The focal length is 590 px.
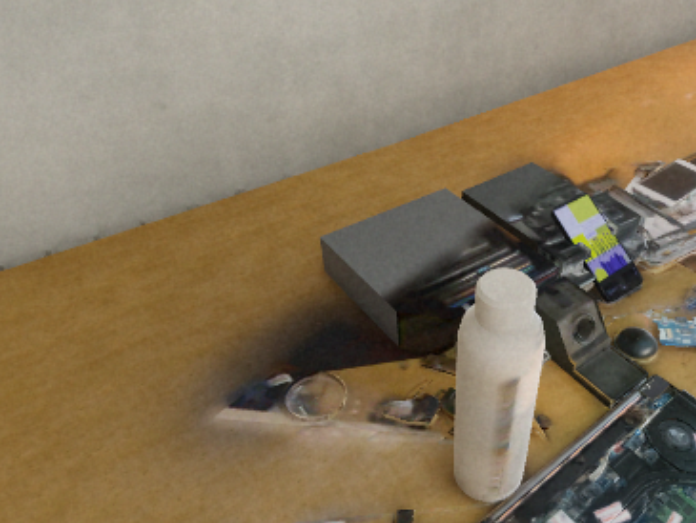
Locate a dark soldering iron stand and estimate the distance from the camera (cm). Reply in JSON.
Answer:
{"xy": [578, 344], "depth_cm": 68.7}

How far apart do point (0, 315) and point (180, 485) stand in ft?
1.293

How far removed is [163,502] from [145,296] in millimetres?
329

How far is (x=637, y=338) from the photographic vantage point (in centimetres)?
70.1

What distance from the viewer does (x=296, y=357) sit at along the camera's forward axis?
2.517 ft

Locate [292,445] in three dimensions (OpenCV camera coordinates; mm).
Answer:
(-46, 202, 666)

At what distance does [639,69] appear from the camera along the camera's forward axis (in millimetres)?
1397

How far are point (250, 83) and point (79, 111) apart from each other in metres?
0.249

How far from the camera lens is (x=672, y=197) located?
820mm

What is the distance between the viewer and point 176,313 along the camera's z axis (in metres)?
0.854

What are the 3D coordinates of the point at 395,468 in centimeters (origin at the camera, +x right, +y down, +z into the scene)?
(6.2, 22.1, 62.6)

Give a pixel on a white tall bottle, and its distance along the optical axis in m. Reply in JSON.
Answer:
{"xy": [492, 407], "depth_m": 0.484}

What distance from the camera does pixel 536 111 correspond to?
1.257m

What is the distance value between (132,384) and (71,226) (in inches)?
13.85

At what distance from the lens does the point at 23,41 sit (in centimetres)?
85.4

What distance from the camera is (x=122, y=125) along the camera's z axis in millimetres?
964
